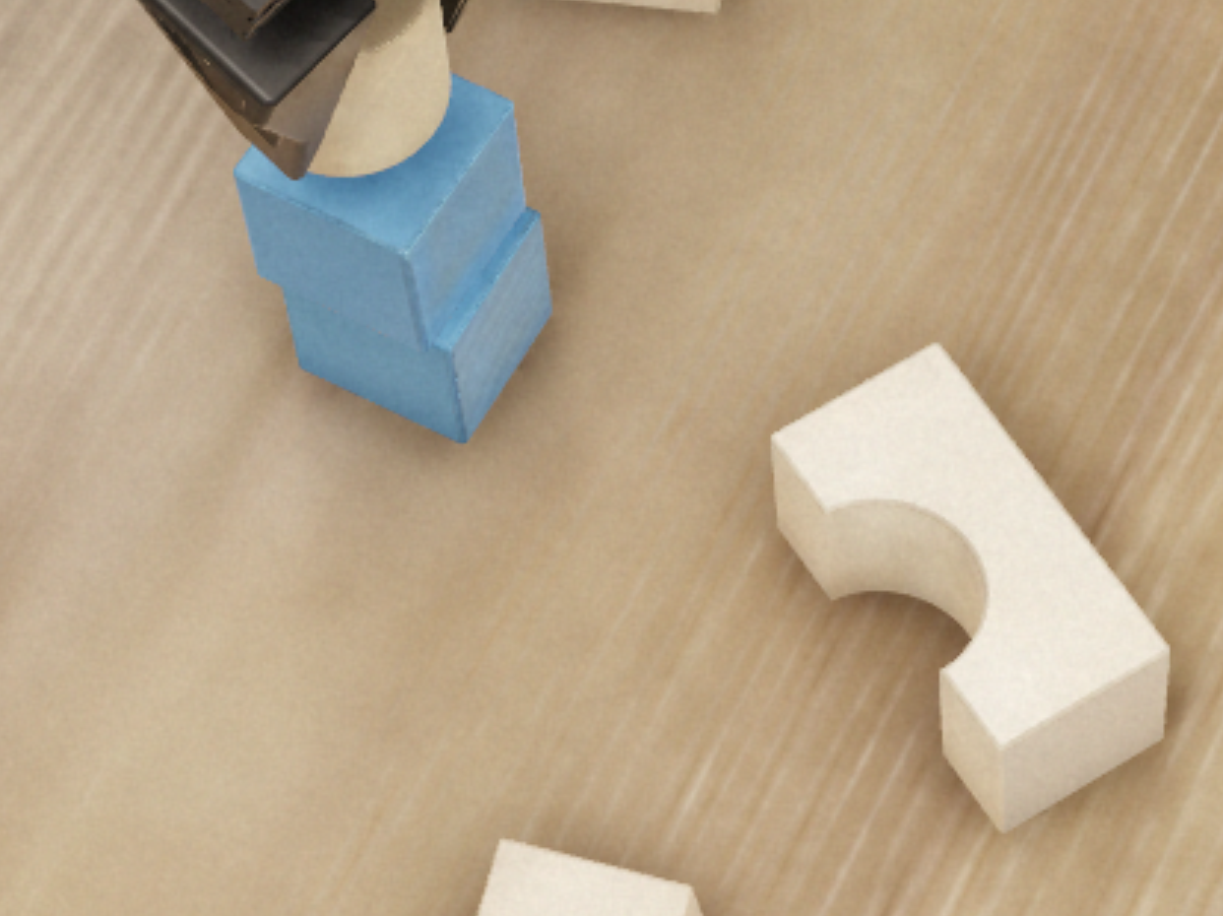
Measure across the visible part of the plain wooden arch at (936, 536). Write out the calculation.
True size: about 6.7 cm
Edges: (836, 399), (1107, 771)
Apparent size = sqrt((1107 - 836)^2 + (771 - 399)^2) = 460 px
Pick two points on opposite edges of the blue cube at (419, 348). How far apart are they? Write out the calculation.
True size: about 3.7 cm
Edges: (325, 380), (551, 306)
Apparent size = sqrt((551 - 325)^2 + (380 - 306)^2) = 238 px
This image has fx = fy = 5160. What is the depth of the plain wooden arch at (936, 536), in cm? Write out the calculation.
Distance from the camera = focal length * true size / apparent size = 5160 * 6.7 / 460 = 75.2 cm
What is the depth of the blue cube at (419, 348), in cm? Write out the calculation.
Distance from the camera = focal length * true size / apparent size = 5160 * 3.7 / 238 = 80.2 cm
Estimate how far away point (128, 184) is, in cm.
81.2
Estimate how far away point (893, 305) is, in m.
0.797
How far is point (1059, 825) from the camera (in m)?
0.753
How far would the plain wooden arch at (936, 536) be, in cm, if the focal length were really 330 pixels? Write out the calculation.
Distance from the camera = focal length * true size / apparent size = 330 * 6.7 / 460 = 4.8 cm
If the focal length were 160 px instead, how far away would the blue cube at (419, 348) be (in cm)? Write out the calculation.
Distance from the camera = focal length * true size / apparent size = 160 * 3.7 / 238 = 2.5 cm
